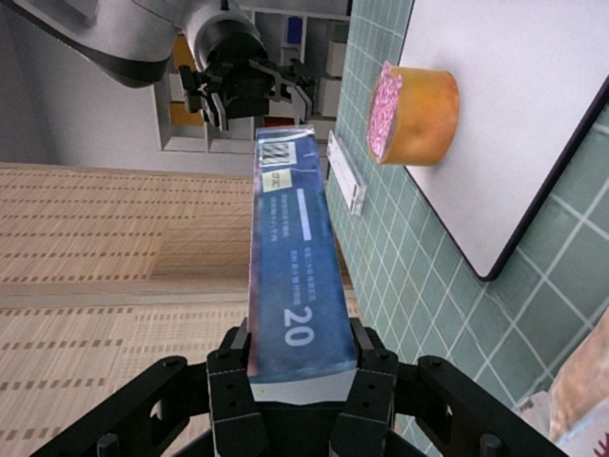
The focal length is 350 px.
Depth estimate for the long white bar at (348, 168), please. (in centimetres) Answer in JSON.

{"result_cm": 64.6}

Tell me how far into the scene the yellow clear tape roll at (431, 110) sits, measured from the camera. (in centimetres) Answer in JSON.

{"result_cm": 31.5}

What's nearer the camera in this picture, the spot at (83, 347) or the spot at (563, 266)? Answer in JSON.

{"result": "spot at (563, 266)"}

Find the real distance, not the image one, between the yellow clear tape roll at (431, 110) and the long white bar at (348, 168). (in centimetres) Answer in JSON.

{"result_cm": 33.2}

